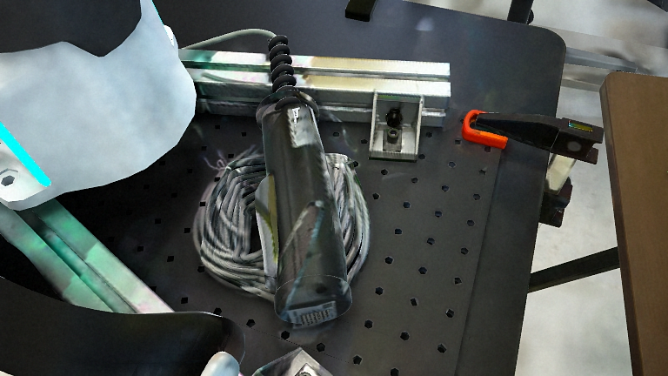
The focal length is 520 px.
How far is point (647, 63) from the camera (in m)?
1.57
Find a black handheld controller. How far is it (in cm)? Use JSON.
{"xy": [309, 275], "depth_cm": 31.9}
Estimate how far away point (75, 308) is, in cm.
22.7
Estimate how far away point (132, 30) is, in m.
0.31
